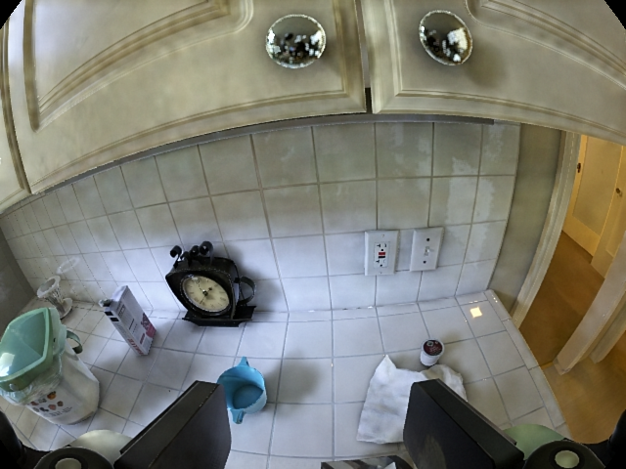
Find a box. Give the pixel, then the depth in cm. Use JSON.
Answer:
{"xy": [133, 324], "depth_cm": 50.8}

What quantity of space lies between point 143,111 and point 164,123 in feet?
0.069

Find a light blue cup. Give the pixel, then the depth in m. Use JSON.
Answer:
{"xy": [239, 393], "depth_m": 0.439}

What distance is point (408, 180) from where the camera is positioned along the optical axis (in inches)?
18.19

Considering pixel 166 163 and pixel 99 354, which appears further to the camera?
pixel 99 354

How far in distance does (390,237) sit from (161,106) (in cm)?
47.3

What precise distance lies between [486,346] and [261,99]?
2.046 ft

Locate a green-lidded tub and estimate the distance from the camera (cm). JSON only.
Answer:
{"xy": [57, 369], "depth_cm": 27.1}

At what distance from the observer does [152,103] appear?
13.5 centimetres

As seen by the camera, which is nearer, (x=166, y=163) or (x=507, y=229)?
(x=166, y=163)

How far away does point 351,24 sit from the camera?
0.115m

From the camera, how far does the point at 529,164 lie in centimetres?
42.8

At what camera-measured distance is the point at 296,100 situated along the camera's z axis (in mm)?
138

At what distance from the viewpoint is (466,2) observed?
0.090m

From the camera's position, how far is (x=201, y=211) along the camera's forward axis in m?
0.515

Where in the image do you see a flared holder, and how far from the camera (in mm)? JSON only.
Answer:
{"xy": [65, 308], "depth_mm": 640}

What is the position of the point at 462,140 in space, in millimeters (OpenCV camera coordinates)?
(285, -180, 413)

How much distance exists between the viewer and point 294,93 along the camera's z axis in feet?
0.439

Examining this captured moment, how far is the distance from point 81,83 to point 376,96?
0.766ft

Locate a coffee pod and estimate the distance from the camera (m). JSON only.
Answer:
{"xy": [431, 347], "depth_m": 0.443}

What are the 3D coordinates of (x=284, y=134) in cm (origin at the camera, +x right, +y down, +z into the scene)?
(-5.1, -17.8, 43.3)

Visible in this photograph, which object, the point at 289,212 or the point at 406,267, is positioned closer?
the point at 289,212
